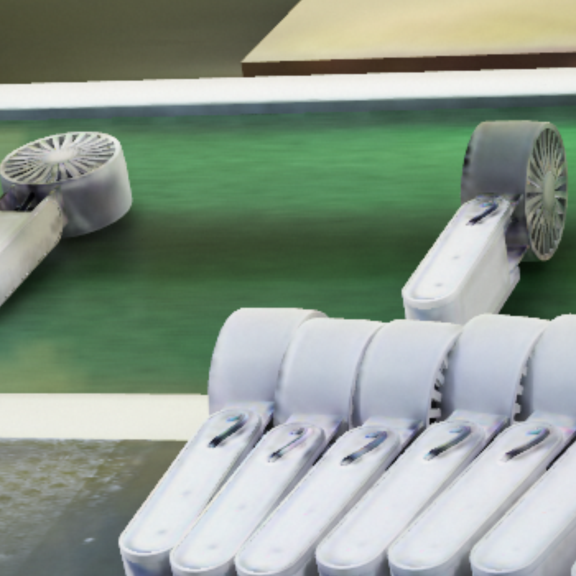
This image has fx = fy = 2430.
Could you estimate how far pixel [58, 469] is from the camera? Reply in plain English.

The camera sees pixel [58, 469] at a depth of 1.02 m.

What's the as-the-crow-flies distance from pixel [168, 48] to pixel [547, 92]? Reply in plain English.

The distance from pixel [168, 48] to pixel [547, 92] is 0.35 m.

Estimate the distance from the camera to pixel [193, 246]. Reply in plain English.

The scene depth at pixel [193, 246] is 1.25 m.

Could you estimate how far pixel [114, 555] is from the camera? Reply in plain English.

Pixel [114, 555] has a depth from the camera of 0.94 m.

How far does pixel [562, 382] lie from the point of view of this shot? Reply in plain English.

Measured from the camera, pixel [562, 382] is 0.90 m away.

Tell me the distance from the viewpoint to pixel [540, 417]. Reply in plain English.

The photo places pixel [540, 417] at a depth of 0.90 m.

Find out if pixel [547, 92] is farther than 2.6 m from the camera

No

